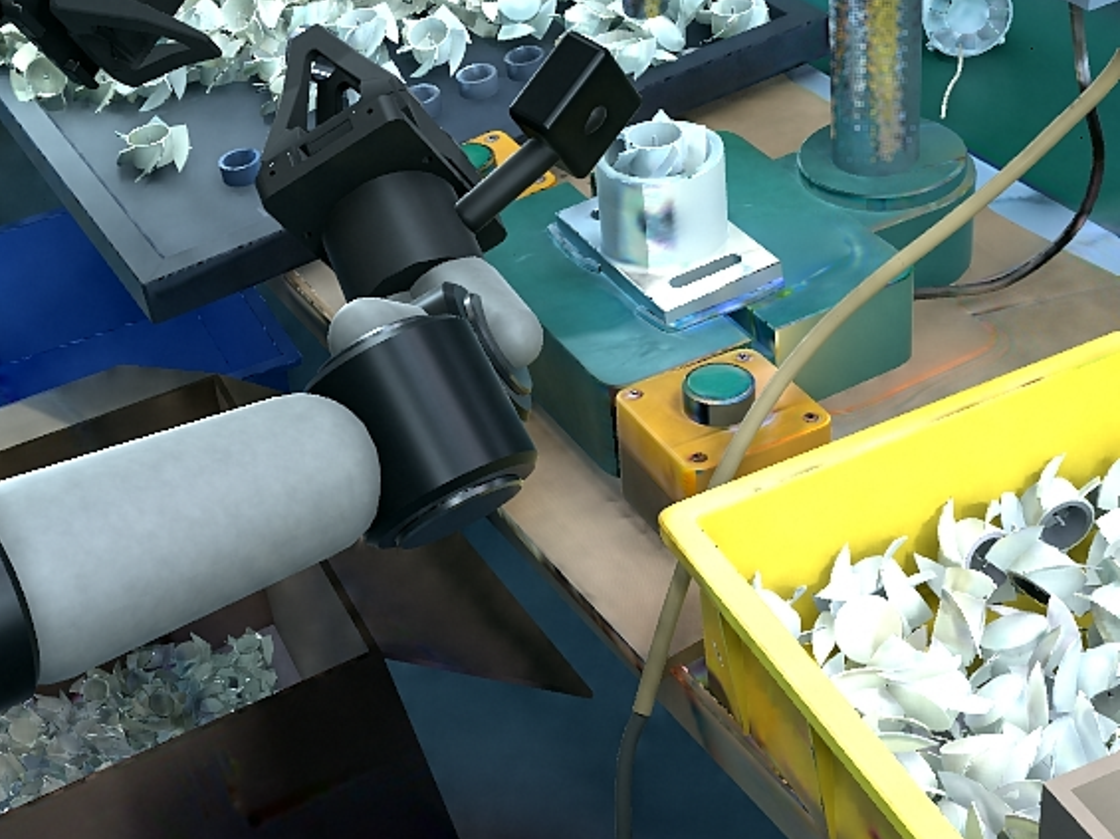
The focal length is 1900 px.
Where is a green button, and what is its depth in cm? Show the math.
Position in the image: (712, 383)
Opposite edges: (687, 382), (749, 382)
Size in pixels = 749 - 687 = 62 px
Actual size ≈ 2.4 cm
Depth = focal length * actual size / size in pixels = 1900 * 2.4 / 62 = 73.5 cm
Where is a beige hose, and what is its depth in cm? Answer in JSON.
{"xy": [924, 246], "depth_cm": 75.2}
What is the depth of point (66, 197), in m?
1.073
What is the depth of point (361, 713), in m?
1.292
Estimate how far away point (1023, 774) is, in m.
0.621
